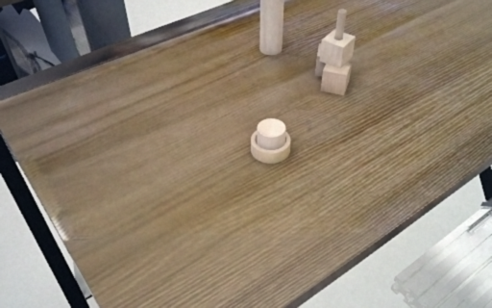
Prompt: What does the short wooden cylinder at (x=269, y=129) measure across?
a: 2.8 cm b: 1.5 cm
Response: a

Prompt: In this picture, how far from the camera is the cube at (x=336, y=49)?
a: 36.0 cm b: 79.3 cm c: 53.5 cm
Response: c

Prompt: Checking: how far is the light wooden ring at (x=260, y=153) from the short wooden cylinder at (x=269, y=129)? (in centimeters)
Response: 2.6 cm

